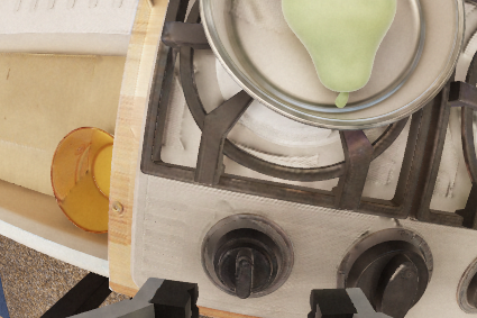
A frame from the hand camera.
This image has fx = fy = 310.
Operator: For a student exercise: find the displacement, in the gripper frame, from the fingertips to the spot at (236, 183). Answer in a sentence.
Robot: In gripper coordinates, the offset from the fingertips to the spot at (236, 183) is 9 mm left, 29 mm up and 56 mm forward.
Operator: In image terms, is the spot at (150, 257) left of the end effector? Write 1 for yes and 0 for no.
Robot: 1
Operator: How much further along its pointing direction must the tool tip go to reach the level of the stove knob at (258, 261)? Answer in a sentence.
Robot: The stove knob at (258, 261) lies ahead of the gripper tips, along the gripper axis, by 53 mm.
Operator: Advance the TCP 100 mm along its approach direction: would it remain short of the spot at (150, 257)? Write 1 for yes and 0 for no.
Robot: 0
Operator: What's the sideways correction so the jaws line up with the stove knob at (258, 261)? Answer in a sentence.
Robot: Relative to the jaws, the side-to-side position of the stove knob at (258, 261) is 1 mm right.
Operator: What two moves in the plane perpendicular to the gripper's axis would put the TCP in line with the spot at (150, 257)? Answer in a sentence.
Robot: To center the spot at (150, 257) on the tool axis, the gripper moves 60 mm left and 15 mm down.
